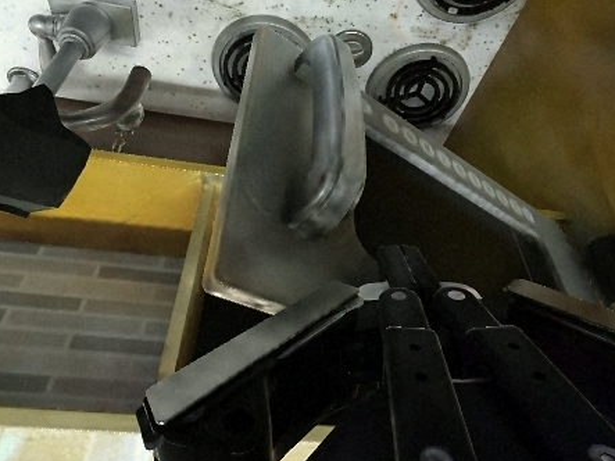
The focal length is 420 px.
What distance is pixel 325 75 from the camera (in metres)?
0.17

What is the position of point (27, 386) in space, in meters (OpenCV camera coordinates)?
(-0.215, 0.117, 0.341)

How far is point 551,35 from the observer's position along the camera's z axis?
1.298 ft

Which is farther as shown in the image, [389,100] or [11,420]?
[389,100]

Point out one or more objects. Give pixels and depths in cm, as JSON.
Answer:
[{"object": "tap spout", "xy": [103, 114], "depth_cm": 35.0}]

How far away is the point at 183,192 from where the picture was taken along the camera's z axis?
0.34m

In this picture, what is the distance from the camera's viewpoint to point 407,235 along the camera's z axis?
220 mm

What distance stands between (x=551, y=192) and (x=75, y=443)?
1.340 ft

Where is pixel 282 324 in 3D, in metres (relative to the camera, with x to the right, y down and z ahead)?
(-0.006, 0.021, 0.103)

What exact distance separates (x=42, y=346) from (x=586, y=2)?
55.7cm

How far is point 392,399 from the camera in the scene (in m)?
0.08

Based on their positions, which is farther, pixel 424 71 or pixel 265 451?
pixel 424 71

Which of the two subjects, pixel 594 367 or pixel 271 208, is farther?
pixel 271 208

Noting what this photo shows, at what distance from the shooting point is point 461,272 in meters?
0.24

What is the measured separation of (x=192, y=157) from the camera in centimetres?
53.8

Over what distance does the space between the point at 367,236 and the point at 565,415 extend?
0.13 m

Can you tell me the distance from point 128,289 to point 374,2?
39.6 cm

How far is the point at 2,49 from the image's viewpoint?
1.634 ft
